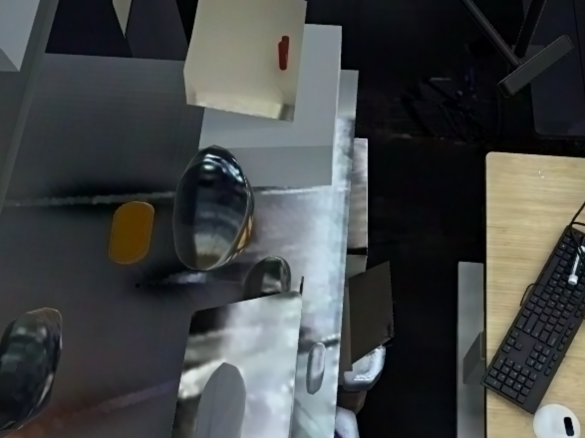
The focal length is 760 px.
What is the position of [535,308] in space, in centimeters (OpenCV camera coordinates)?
(54.2, 19.9, 169.8)

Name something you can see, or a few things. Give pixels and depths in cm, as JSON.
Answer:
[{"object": "black keyboard", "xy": [541, 347], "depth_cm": 165.8}]

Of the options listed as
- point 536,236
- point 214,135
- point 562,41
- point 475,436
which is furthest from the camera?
point 475,436

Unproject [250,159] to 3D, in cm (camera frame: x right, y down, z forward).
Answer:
(-9.0, -12.8, 163.4)

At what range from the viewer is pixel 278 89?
159.2 centimetres

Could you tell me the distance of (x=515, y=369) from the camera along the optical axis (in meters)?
1.64

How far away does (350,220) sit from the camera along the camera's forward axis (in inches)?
74.72

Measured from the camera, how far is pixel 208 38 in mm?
1545

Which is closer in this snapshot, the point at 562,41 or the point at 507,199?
the point at 562,41

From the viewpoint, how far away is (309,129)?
159.9 cm

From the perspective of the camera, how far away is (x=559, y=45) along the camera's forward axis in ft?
4.83

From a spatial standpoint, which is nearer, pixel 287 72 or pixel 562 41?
pixel 562 41

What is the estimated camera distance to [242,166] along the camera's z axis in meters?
1.66

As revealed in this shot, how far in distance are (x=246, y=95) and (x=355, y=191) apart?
491 millimetres

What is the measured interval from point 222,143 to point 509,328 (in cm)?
75.0

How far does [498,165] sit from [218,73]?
0.76m

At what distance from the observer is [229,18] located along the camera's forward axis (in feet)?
5.19

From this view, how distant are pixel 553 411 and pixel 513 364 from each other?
0.408ft
